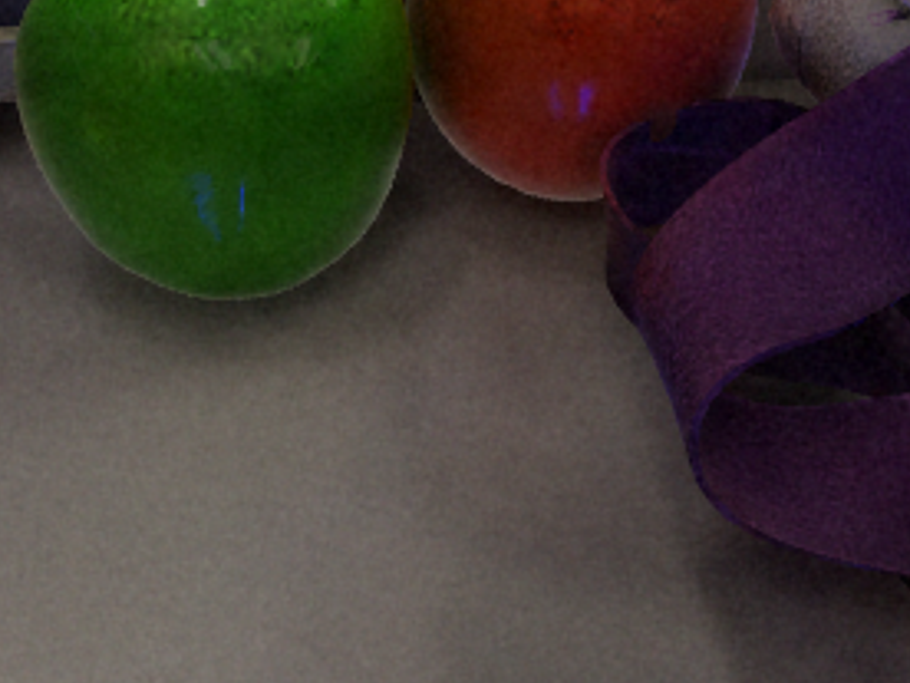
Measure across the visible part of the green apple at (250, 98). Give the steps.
True size ≈ 7.8 cm
Opposite edges: (16, 98), (411, 98)
Apparent size = 411 - 16 = 395 px
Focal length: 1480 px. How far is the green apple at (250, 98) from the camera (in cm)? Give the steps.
Distance = focal length · true size / apparent size = 1480 · 7.8 / 395 = 29.2 cm
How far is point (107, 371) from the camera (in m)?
0.298
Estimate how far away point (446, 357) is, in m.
0.299
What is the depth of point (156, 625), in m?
0.246
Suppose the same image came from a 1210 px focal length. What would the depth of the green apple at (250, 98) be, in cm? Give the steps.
Distance = focal length · true size / apparent size = 1210 · 7.8 / 395 = 23.9 cm
